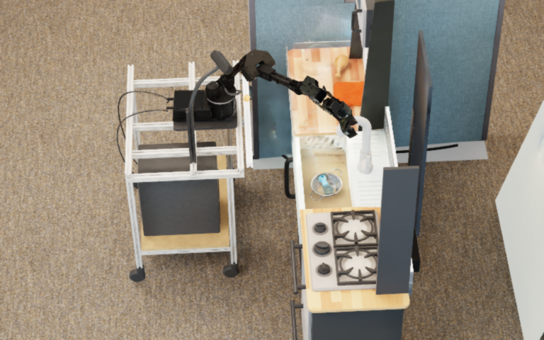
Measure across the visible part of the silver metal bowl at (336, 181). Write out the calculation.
True size ≈ 9.5 cm
Edge pixels: (312, 189), (341, 179)
Size in the image = √((341 − 312)² + (189 − 179)²) = 31 px
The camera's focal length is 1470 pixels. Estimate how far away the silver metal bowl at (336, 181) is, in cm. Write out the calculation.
Distance = focal length × true size / size in the image = 1470 × 9.5 / 31 = 450.5 cm
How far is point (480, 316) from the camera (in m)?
4.776
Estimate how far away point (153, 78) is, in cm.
556.9
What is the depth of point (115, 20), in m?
5.797
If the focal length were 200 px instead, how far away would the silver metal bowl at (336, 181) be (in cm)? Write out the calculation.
Distance = focal length × true size / size in the image = 200 × 9.5 / 31 = 61.3 cm
